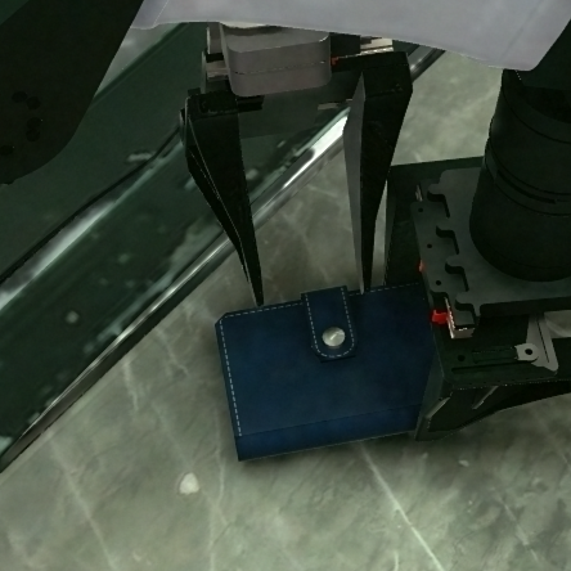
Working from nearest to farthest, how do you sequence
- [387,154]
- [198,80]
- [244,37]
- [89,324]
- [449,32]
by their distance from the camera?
[449,32] < [244,37] < [387,154] < [89,324] < [198,80]

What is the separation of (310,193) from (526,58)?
0.304 m

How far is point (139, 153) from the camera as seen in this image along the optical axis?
1.186 meters

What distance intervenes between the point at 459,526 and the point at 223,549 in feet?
0.351

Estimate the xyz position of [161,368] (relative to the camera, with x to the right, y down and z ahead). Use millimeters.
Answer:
(-59, 39, 1117)

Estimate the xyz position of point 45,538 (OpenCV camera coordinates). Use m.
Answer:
(-0.109, 0.115, 1.069)

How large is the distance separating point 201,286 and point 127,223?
54 mm

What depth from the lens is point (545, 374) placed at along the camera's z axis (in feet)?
3.310

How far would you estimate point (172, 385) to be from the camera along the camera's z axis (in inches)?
43.73

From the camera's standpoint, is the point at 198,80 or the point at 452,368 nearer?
the point at 452,368

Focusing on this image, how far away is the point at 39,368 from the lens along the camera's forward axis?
1.121 m

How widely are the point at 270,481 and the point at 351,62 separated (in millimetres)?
202

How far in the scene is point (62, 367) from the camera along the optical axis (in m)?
1.120

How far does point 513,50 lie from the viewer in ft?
2.859

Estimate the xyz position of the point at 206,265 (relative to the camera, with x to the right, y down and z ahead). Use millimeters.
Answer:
(-39, -10, 1151)

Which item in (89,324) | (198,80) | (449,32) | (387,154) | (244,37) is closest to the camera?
(449,32)

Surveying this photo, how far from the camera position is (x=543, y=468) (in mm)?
1070

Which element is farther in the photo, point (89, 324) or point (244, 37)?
point (89, 324)

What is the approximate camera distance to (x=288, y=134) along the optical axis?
3.907 feet

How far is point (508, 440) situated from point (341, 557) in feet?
0.318

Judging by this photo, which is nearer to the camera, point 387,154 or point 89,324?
point 387,154

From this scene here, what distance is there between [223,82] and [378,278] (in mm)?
132

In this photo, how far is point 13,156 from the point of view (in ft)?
2.660
